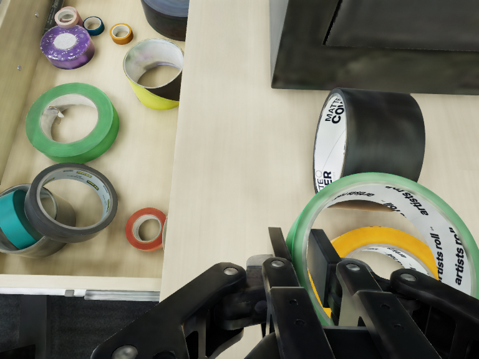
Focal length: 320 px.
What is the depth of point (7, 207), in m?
0.342
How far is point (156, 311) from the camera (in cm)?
9.3
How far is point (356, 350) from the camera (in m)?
0.084
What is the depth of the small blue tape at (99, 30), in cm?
52.8
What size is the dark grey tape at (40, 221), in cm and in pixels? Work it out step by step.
Physical size ≈ 9.8 cm
Opposite edges: (53, 239), (89, 166)
Apparent size = √((89 - 53)² + (239 - 166)²) = 81 px
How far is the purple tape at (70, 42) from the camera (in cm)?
47.3
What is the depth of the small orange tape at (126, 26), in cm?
51.5
